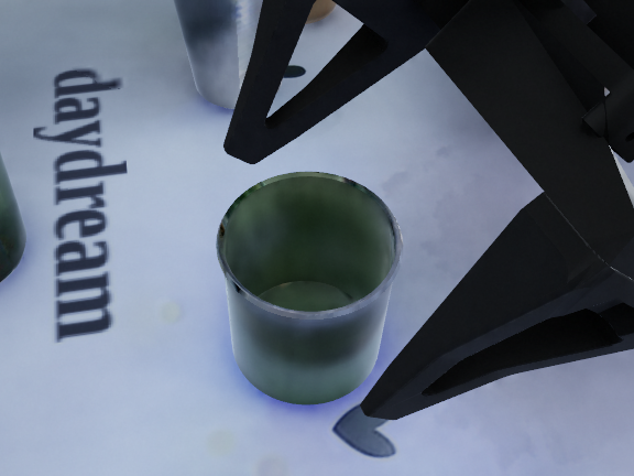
Q: Where along the depth axis is the green cup near (298, 335), counting from the camera?
A: ~0.332 m
Q: Tell me whether the spot at pixel (288, 121) is closer to the camera than the spot at pixel (283, 218).
A: yes
Q: From where this photo was taken, how far away is the spot at pixel (335, 186)?
A: ~0.366 m
Q: Does the spot at pixel (249, 121) sit beyond the 0.6 m mark from the camera?
A: no
Q: distance from camera to the spot at pixel (447, 392)?
A: ~0.217 m
Q: what depth is the spot at pixel (477, 279) at
A: ~0.181 m
